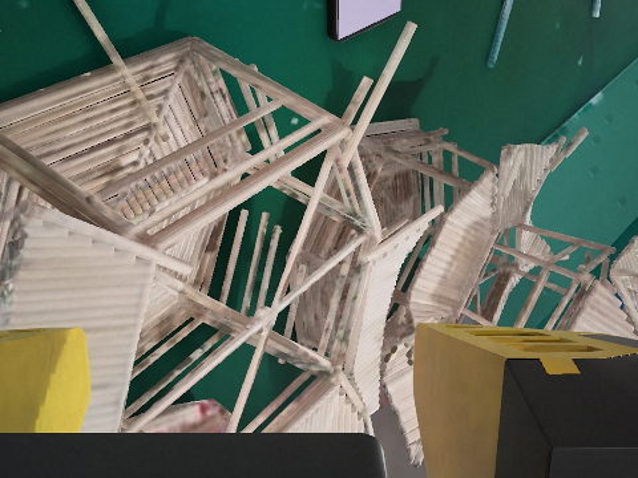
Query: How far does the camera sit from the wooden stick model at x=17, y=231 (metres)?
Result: around 0.276 m
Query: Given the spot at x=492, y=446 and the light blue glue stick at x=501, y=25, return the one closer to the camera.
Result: the spot at x=492, y=446
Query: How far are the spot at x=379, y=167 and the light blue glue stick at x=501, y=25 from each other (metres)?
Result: around 0.233 m
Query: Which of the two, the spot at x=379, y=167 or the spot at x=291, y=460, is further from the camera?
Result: the spot at x=379, y=167
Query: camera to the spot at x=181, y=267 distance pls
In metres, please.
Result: around 0.331 m
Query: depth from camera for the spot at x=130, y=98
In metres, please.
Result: around 0.425 m
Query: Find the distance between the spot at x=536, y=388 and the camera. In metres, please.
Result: around 0.085 m
